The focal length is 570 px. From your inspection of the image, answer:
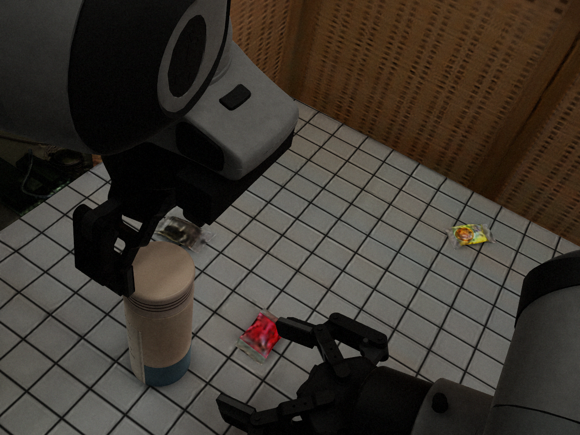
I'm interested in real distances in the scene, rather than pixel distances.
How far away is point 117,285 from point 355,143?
1.887 ft

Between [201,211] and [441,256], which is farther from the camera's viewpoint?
[441,256]

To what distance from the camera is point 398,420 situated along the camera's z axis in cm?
40.0

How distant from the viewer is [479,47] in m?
1.031

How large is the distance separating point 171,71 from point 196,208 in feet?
0.403

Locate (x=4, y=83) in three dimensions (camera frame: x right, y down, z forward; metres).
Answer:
(-0.095, -0.045, 0.188)

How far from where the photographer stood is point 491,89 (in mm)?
1064

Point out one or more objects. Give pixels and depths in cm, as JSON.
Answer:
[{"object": "red wrapped candy", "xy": [261, 340], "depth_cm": 65.1}, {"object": "beige canister", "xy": [149, 343], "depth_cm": 53.2}, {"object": "dark wrapped candy", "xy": [181, 235], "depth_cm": 73.0}, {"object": "yellow wrapped candy", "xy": [469, 234], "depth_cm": 81.2}]

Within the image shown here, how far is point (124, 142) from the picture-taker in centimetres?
21.8

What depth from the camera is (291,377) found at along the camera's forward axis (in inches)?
24.98

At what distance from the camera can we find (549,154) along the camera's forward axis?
1.076 m

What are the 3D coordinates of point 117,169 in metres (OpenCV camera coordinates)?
(-0.109, -0.031, 0.358)

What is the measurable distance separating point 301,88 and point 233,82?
102.2cm

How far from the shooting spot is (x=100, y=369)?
606 millimetres

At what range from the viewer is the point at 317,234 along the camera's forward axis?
2.554ft

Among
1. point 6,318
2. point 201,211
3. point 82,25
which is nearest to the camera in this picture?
point 82,25

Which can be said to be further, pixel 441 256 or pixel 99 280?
pixel 441 256

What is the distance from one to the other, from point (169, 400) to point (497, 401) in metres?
0.381
